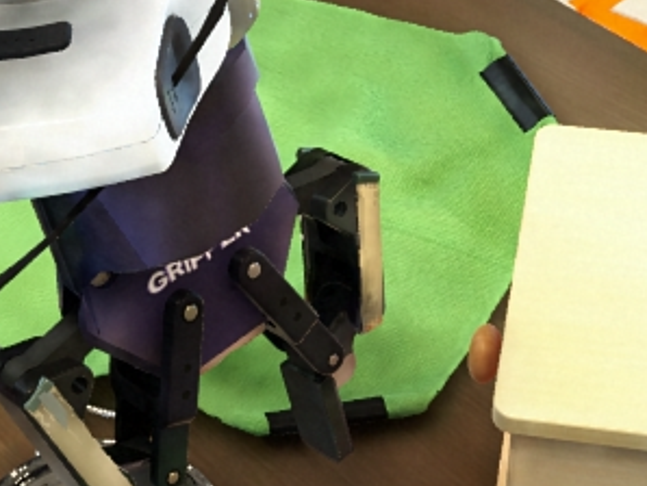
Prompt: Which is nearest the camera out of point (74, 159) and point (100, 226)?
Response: Point (74, 159)

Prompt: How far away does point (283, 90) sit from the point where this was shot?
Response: 788mm

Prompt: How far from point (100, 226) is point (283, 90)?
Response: 362mm

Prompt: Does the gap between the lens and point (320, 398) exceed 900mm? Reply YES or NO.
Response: NO

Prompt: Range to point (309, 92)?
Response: 786mm

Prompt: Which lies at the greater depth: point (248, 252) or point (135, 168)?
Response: Point (248, 252)

